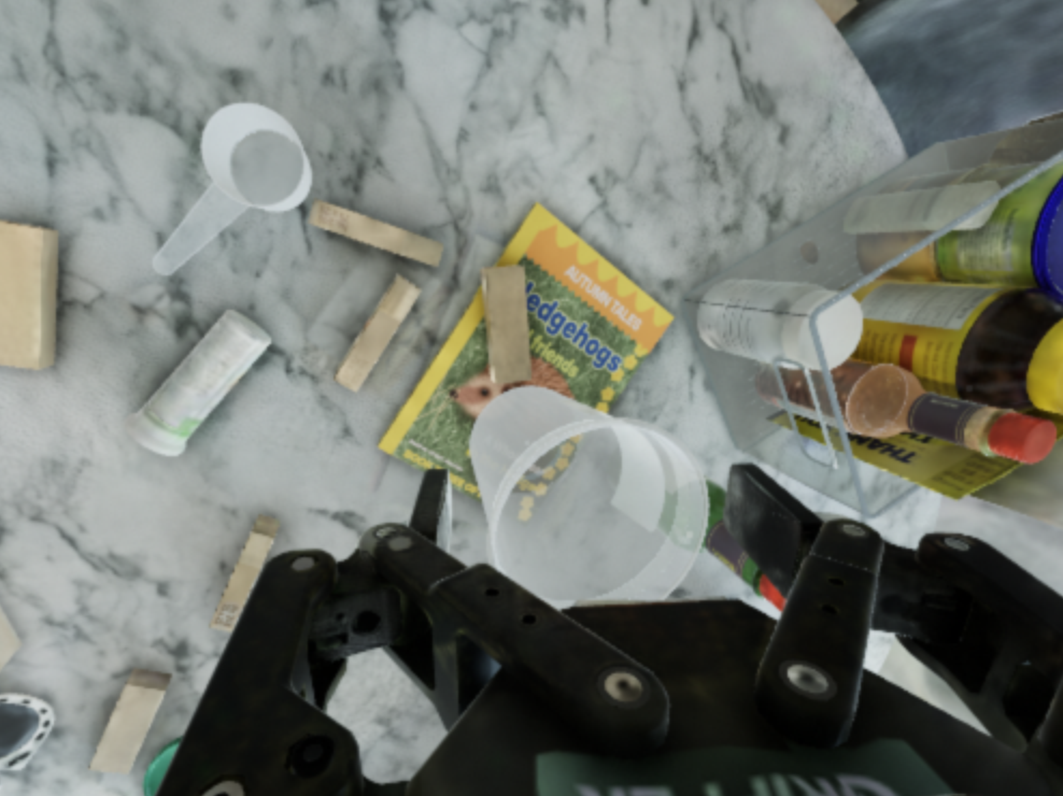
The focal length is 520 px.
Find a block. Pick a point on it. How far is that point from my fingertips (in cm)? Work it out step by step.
Where the fingertips would meet: at (583, 478), depth: about 17.2 cm
Block: at (13, 248), depth: about 26.9 cm
Ahead = object depth - fingertip depth = 26.9 - 17.2 = 9.7 cm
Right of the fingertips: about -27.9 cm
Down from the fingertips: about -10.6 cm
Straight-line distance = sqrt(ahead^2 + right^2 + down^2) = sqrt(9.7^2 + (-27.9)^2 + (-10.6)^2) = 31.4 cm
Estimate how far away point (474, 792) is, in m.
0.064
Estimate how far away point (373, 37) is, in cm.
29.6
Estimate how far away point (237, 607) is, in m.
0.345
